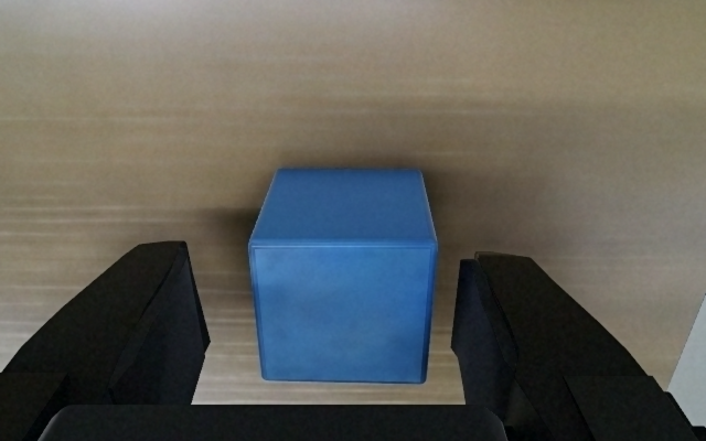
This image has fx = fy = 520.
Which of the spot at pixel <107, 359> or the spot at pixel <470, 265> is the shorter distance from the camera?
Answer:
spot at pixel <107, 359>
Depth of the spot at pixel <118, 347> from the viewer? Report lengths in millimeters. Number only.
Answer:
71
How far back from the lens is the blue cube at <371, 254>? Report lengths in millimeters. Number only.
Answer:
79
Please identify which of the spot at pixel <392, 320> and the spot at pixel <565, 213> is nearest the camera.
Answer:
spot at pixel <392, 320>
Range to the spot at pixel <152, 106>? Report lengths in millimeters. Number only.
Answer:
98
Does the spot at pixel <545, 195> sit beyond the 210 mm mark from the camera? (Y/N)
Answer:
N
